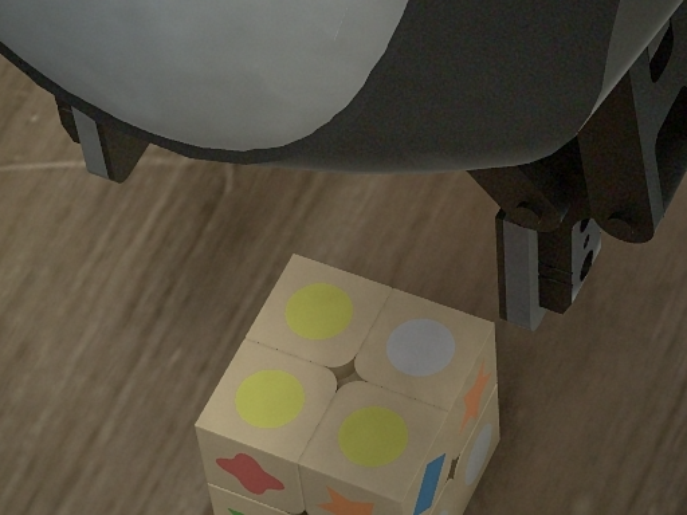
Q: The wooden puzzle cube at pixel [303, 386] and pixel [423, 412]: distance? Tell me briefly.
A: Somewhere around 0.027 m.
Q: Pixel [259, 486] and pixel [209, 419]: distance? Tell me briefly.
A: Somewhere around 0.020 m.
Q: Pixel [293, 366] and pixel [459, 240]: distance? Tell me briefly.
A: Somewhere around 0.091 m.
Q: Pixel [438, 248] and pixel [356, 156]: distance? Tell me briefly.
A: Somewhere around 0.410 m.
